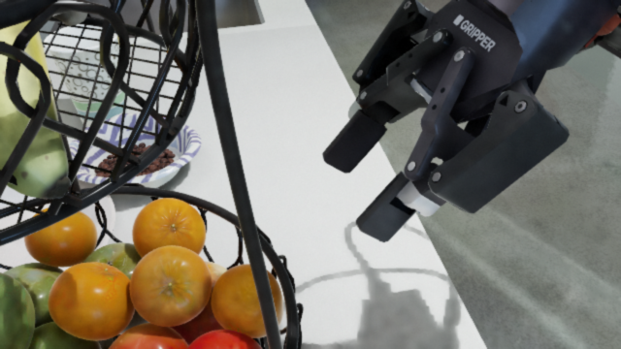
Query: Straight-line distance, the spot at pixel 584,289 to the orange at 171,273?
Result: They're about 154.9 cm apart.
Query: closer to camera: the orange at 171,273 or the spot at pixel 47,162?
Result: The nearer one is the spot at pixel 47,162.
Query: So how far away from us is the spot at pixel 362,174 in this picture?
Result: 66.7 cm or so.
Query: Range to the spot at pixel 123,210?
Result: Roughly 63.0 cm from the viewpoint.
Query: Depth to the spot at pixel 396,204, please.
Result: The camera is 30.4 cm from the spot at pixel 396,204.
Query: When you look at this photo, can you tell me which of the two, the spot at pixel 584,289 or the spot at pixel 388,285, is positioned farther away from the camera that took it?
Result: The spot at pixel 584,289.
